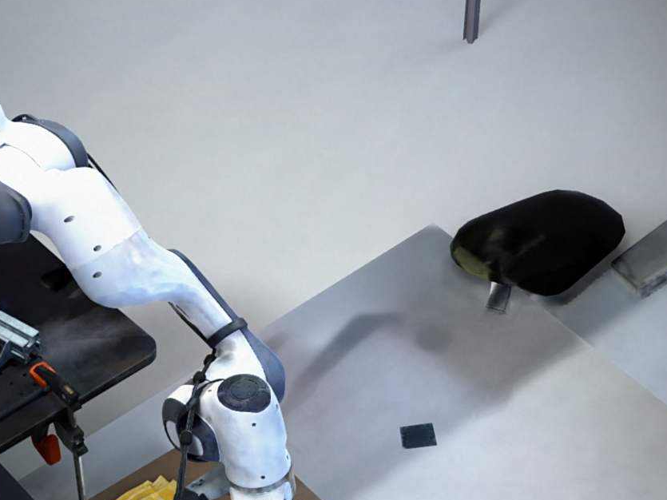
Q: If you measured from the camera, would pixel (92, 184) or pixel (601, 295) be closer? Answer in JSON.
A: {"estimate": "pixel (92, 184)"}
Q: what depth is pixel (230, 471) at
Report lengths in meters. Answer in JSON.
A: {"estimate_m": 3.57}
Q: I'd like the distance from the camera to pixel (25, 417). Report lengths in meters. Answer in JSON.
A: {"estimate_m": 3.90}
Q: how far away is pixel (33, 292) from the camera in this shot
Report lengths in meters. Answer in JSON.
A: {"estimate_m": 4.07}
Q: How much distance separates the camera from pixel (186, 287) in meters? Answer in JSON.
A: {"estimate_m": 3.59}
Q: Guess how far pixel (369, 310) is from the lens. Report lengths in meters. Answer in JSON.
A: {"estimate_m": 5.13}
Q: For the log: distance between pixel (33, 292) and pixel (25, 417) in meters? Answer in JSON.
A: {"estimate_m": 0.25}
